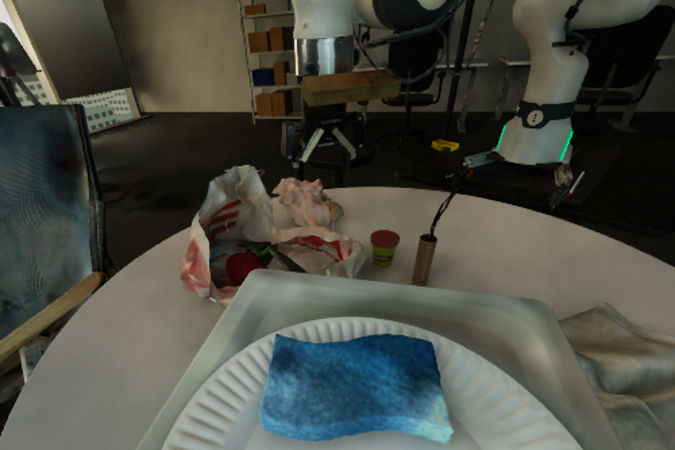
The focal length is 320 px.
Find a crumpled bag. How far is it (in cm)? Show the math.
Location: (299, 200)
Endpoints: (290, 219), (322, 192)
Size in pixels = √((322 − 290)² + (219 − 192)²) = 42 px
Physical size ≈ 9.7 cm
Distance = focal length × physical size ÷ size in pixels = 320 × 9.7 ÷ 42 = 73.9 cm
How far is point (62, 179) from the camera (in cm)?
102.1
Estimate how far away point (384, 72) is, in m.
0.455
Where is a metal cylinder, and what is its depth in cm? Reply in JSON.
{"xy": [424, 262], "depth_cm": 50.1}
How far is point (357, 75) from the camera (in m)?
0.446
